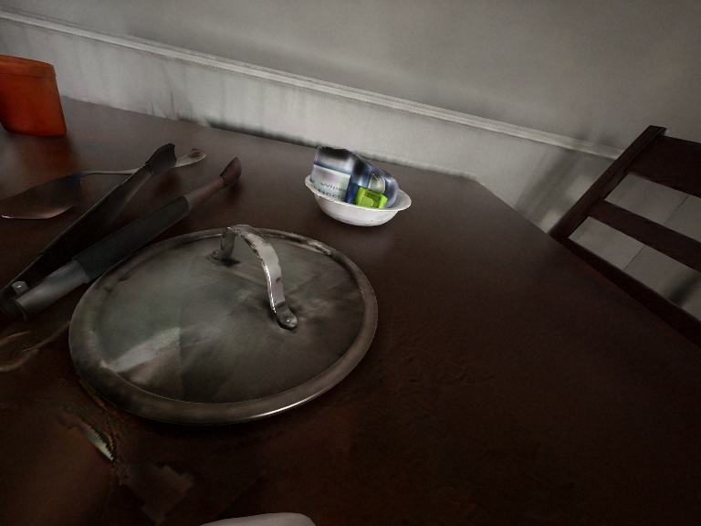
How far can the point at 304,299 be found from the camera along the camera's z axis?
20.2 cm

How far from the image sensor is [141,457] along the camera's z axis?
0.117 meters

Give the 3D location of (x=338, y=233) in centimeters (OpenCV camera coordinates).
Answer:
(-1.4, -3.4, 32.0)

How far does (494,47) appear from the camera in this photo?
0.578m

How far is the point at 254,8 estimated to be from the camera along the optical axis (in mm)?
541

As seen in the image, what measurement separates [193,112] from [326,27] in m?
0.337

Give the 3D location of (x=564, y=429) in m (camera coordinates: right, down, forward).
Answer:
(0.127, 0.099, 0.167)

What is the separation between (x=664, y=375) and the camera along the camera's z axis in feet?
0.741

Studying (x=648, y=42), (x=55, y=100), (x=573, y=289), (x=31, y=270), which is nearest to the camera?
(x=31, y=270)

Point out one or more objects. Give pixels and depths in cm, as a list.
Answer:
- white small bowl [346,216]: 32.6 cm
- gray utensil [57,200]: 25.4 cm
- silver pot lid [276,346]: 16.6 cm

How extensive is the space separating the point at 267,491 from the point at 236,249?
0.176m

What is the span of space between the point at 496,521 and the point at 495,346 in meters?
0.115

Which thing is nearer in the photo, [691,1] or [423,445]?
[423,445]

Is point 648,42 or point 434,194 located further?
point 648,42

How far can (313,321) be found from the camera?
0.188m

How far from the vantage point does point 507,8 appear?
54.6cm

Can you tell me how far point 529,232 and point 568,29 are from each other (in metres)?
0.457

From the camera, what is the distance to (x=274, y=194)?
376 millimetres
